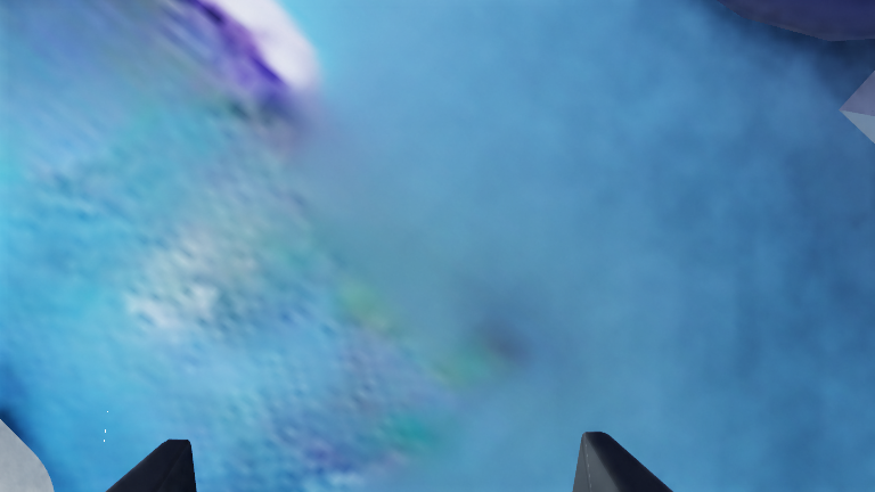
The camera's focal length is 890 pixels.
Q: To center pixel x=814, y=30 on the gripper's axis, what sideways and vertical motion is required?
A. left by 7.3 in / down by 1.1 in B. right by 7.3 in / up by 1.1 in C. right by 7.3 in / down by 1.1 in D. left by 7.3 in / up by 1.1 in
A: C.
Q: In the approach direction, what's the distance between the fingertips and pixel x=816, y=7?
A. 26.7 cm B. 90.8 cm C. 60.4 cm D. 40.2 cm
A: A.
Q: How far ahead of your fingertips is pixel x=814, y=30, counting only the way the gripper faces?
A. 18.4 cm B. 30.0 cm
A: B.
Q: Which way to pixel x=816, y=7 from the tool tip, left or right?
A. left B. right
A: B.
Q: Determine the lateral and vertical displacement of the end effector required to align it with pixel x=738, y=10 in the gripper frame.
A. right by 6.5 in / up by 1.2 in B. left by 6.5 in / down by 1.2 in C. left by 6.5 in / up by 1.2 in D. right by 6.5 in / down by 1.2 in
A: D.
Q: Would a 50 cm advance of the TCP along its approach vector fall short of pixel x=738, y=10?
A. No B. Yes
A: A.
